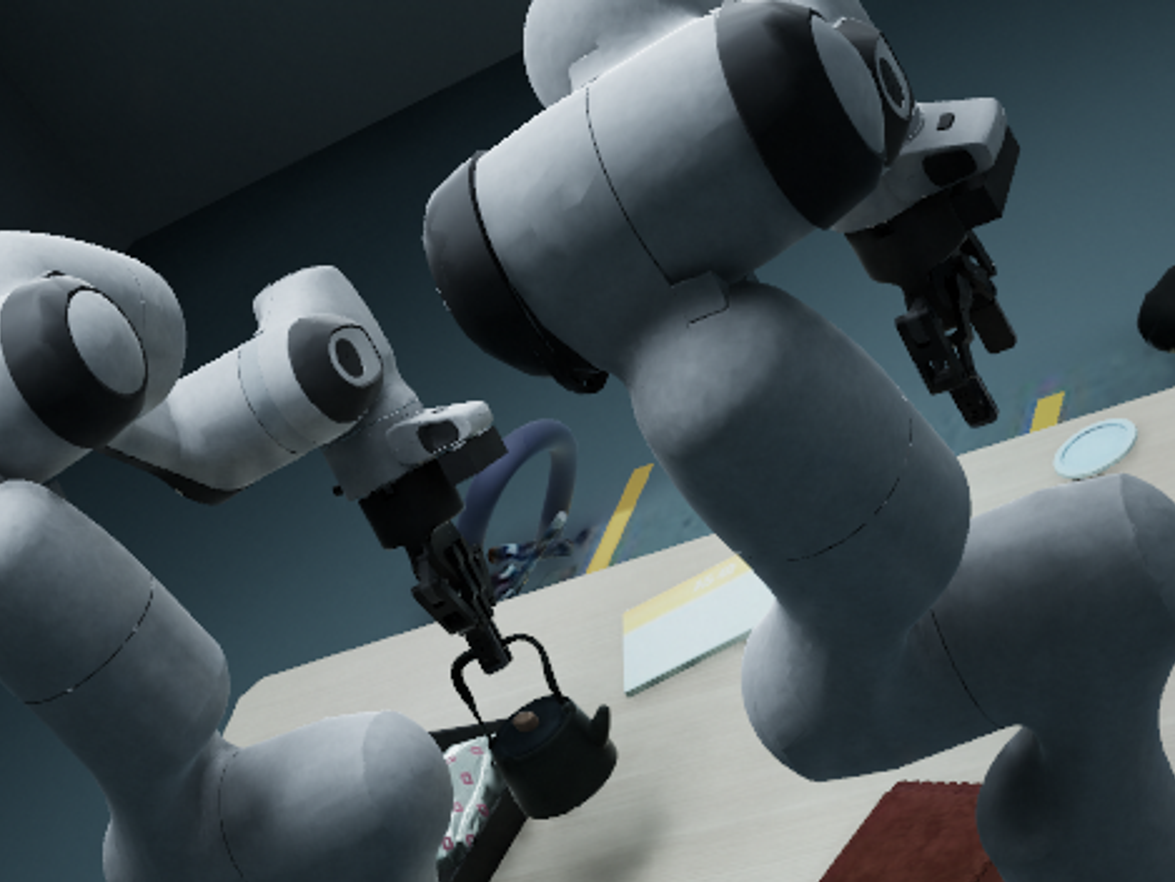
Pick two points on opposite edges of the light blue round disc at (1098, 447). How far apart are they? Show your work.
Actual size ~ 7.7 cm
Edge pixels: (1054, 469), (1137, 428)
Size in the image = sqrt((1137 - 1054)**2 + (469 - 428)**2) = 93 px
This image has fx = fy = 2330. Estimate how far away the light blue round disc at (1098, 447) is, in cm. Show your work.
Distance from the camera = focal length * actual size / size in the image = 2330 * 7.7 / 93 = 192.9 cm
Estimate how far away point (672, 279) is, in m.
1.034
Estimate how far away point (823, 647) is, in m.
1.167
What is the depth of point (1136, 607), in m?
1.165
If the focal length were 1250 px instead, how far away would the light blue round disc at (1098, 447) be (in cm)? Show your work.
Distance from the camera = focal length * actual size / size in the image = 1250 * 7.7 / 93 = 103.5 cm
